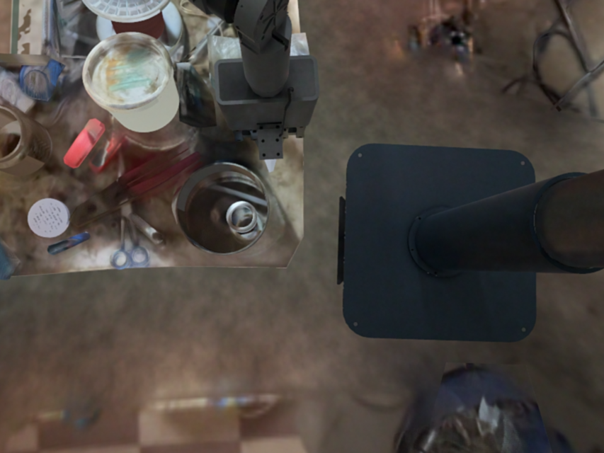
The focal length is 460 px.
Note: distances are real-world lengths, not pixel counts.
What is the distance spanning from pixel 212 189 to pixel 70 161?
0.675ft

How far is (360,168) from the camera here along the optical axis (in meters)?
1.26

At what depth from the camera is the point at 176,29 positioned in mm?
696

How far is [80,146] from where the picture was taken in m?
0.66

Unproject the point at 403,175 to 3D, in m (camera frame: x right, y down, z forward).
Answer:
(0.280, -0.139, 1.271)

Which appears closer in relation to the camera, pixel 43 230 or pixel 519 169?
pixel 43 230

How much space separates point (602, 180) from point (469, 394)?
40.02 inches

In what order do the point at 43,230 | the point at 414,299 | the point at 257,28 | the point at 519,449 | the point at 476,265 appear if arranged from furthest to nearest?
the point at 519,449
the point at 414,299
the point at 476,265
the point at 43,230
the point at 257,28

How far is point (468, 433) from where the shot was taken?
4.579 ft

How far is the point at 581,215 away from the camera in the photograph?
1.957 ft

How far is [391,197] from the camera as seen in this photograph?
126.3 cm

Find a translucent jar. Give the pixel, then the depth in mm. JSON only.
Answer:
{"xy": [6, 134], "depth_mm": 671}

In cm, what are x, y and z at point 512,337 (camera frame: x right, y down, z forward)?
(56.7, 29.9, 125.4)

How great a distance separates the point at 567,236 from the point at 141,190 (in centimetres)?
60.0

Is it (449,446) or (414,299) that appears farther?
(449,446)

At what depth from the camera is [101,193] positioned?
2.194ft

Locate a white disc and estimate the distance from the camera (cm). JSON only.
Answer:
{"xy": [48, 215], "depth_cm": 66.2}

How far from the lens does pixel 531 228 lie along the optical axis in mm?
696

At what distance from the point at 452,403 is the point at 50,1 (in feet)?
4.70
